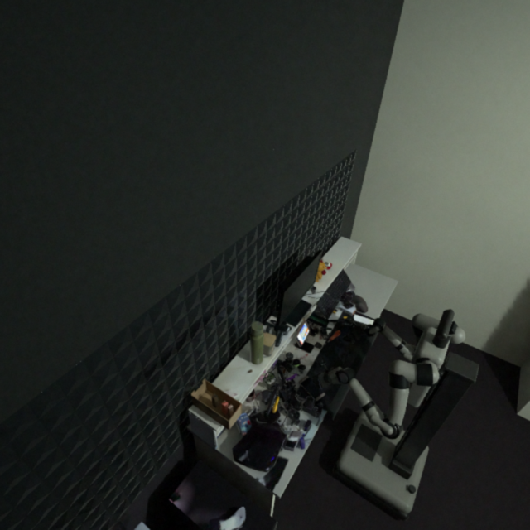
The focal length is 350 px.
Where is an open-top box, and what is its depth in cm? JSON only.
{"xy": [202, 392], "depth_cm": 169.1}
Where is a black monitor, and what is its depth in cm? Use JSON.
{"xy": [294, 289], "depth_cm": 191.5}
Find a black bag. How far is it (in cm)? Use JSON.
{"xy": [271, 441], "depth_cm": 169.4}
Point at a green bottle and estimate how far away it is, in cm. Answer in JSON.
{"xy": [257, 357], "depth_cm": 180.5}
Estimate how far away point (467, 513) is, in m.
2.17
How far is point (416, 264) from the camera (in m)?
3.08
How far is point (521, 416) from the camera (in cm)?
267.8
